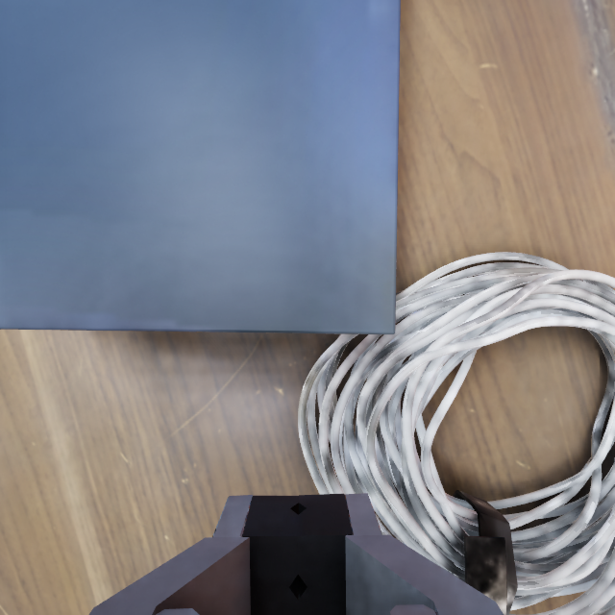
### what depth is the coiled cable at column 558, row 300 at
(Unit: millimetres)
177

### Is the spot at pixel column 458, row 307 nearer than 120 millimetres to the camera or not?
No.

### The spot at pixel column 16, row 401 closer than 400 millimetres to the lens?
Yes.

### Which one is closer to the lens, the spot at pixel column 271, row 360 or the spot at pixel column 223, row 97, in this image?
spot at pixel column 223, row 97

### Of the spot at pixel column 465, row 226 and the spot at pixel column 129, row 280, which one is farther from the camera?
spot at pixel column 465, row 226

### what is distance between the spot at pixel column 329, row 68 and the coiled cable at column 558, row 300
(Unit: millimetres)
138

